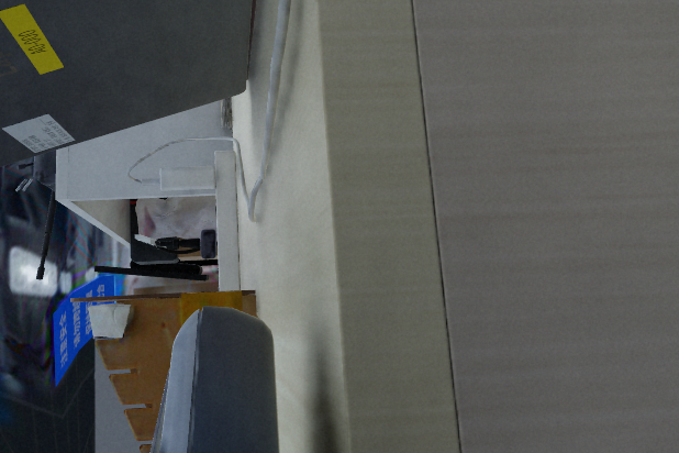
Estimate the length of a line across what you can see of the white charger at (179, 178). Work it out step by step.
Actual span ~ 9.4 cm
Edge pixels: (141, 180), (215, 177)
Span in the image = sqrt((215 - 141)**2 + (180 - 177)**2) = 74 px
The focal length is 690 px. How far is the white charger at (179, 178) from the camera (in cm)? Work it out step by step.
Depth = focal length * actual span / span in the image = 690 * 9.4 / 74 = 87.6 cm
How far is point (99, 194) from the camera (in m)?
0.96
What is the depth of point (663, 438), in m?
0.16
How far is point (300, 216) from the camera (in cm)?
22.7
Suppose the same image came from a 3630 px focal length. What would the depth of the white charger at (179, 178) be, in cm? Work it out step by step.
Depth = focal length * actual span / span in the image = 3630 * 9.4 / 74 = 461.1 cm
